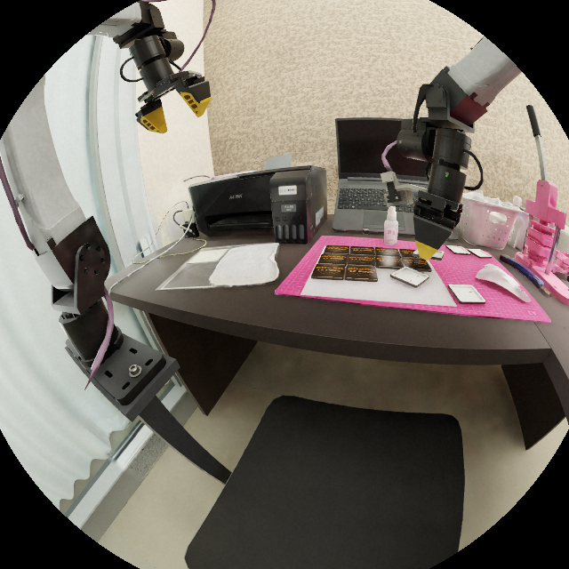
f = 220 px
Query: Estimate how far from the lens the pale pink basket at pixel 474,222 is. (in centimetres) Return JSON.
Result: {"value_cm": 39.9}
Query: Camera-to-pink badge press at pixel 528,243 range? (in centimetres) Return JSON.
Result: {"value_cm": 27.8}
Query: does the camera sit more than 20 centimetres from the clear plastic bag at pixel 191,278
Return JSON.
Result: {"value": true}
